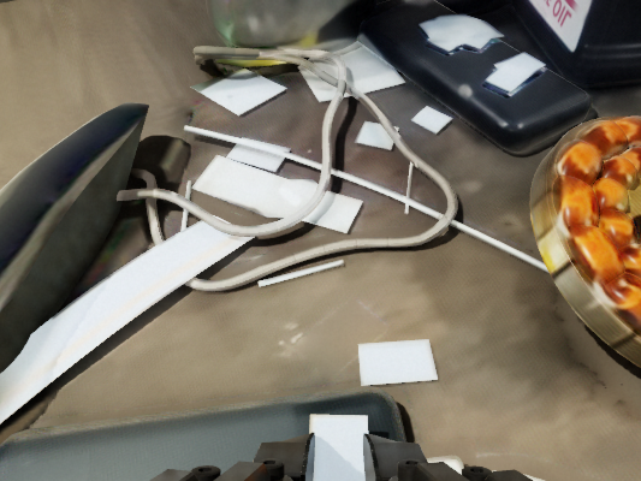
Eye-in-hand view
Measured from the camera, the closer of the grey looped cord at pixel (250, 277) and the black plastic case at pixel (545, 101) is the grey looped cord.
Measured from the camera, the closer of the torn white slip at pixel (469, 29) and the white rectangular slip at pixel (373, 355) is the white rectangular slip.
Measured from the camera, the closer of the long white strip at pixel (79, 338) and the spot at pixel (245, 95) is the long white strip at pixel (79, 338).
